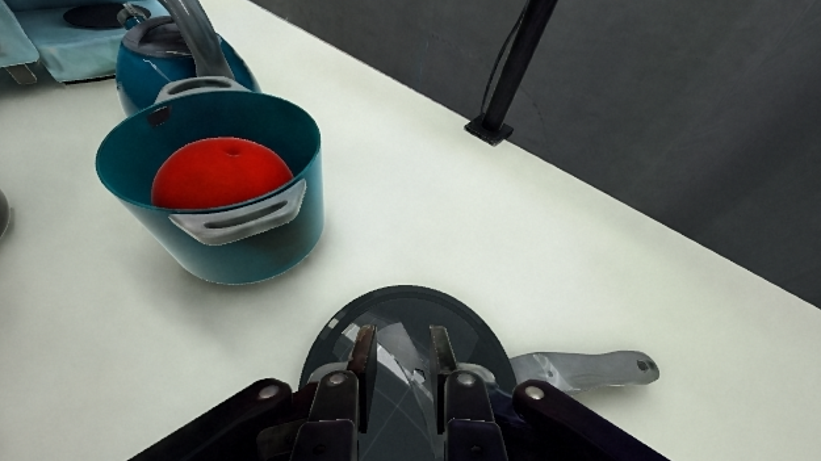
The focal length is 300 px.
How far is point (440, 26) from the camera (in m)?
0.78
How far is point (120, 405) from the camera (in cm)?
15.8
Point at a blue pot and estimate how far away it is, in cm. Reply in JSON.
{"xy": [256, 226], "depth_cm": 13.9}
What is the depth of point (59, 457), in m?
0.14
